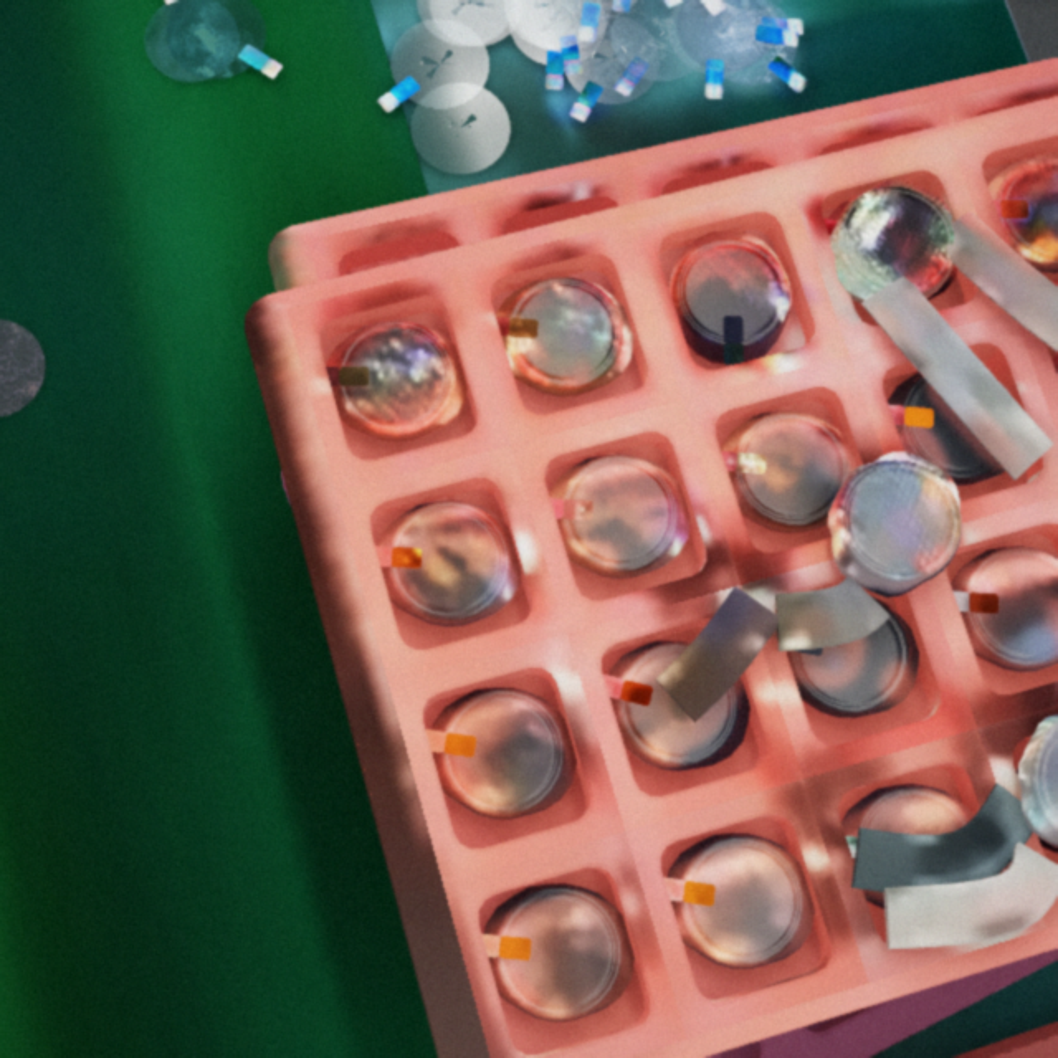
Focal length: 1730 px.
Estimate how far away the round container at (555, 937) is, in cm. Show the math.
Actual span ≈ 4.8 cm
Edges: (541, 884), (578, 1019)
Span in pixels = √((578 − 541)² + (1019 − 884)²) = 140 px
Depth = focal length × actual span / span in pixels = 1730 × 4.8 / 140 = 59.3 cm
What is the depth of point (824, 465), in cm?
65.3
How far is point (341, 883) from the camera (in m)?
0.690
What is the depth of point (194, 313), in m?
0.742
